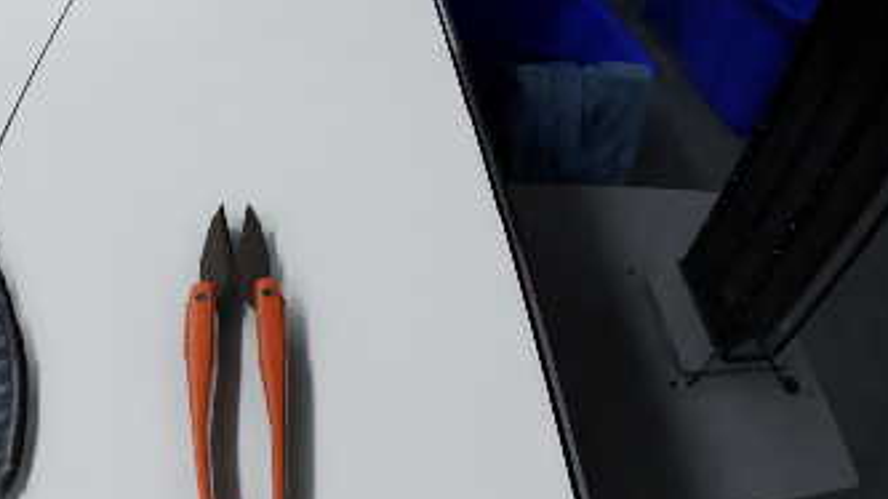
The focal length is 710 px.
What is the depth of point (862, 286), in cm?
149.9
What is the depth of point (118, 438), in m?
0.151
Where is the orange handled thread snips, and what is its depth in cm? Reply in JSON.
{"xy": [201, 350], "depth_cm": 15.6}
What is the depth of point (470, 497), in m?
0.154
